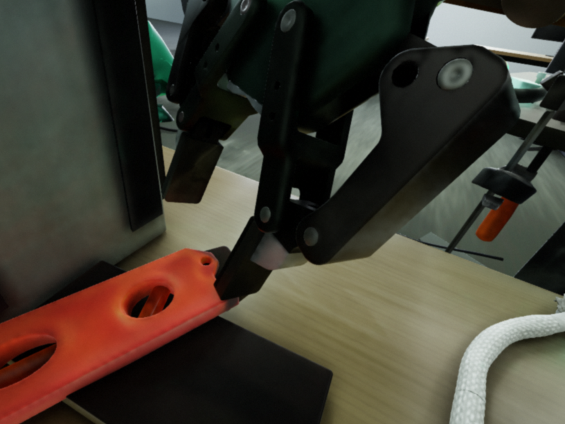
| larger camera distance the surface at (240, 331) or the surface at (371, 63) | the surface at (240, 331) |
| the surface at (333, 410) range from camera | 14.5cm |
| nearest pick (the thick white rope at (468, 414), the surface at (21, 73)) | the surface at (21, 73) |
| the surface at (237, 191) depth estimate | 29.4cm |
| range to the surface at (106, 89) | 14.3cm |
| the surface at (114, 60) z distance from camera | 13.7cm |
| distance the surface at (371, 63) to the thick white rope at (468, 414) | 16.0cm |
